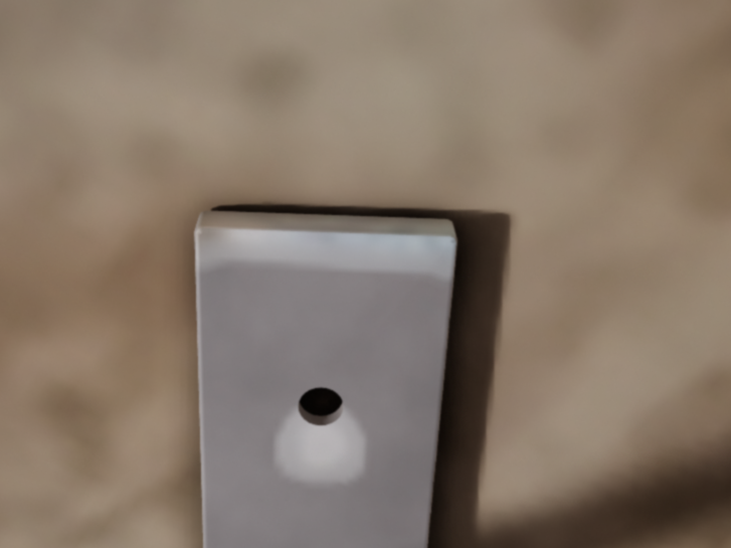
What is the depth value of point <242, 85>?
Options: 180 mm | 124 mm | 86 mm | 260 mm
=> 86 mm
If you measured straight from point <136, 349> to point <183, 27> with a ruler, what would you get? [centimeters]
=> 3.1 cm
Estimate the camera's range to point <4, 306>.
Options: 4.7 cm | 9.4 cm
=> 9.4 cm
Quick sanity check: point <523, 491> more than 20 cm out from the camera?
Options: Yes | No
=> No
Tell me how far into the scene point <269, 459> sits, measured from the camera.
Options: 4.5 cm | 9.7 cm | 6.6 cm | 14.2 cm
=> 9.7 cm
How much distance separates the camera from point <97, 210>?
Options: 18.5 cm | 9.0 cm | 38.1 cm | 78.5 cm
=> 9.0 cm
